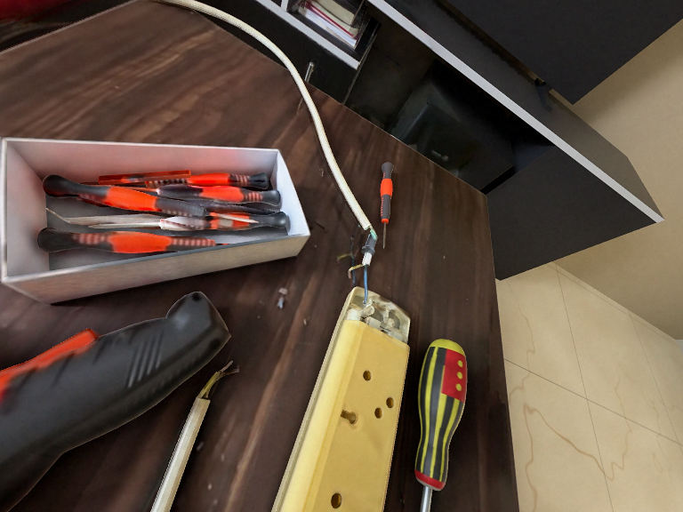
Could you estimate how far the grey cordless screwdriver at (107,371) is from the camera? 11.7 cm
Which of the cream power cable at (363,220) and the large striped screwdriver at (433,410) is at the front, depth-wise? the large striped screwdriver
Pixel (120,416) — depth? 11.8 cm
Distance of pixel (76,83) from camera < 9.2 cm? no
